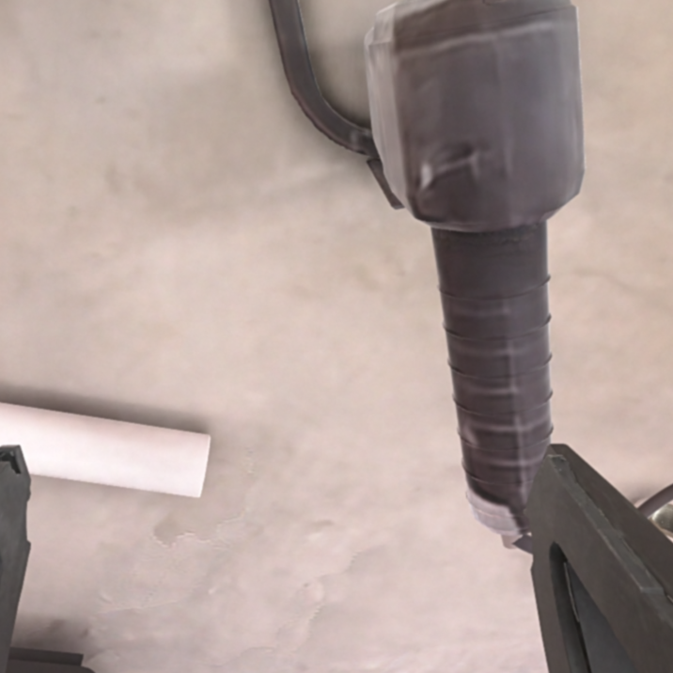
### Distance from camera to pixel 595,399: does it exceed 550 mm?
No.

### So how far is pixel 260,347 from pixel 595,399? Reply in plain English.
~181 mm

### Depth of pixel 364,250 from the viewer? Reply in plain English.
324 mm from the camera.

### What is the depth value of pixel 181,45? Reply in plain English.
Roughly 270 mm from the viewpoint.

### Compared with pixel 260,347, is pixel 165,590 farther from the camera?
Yes.

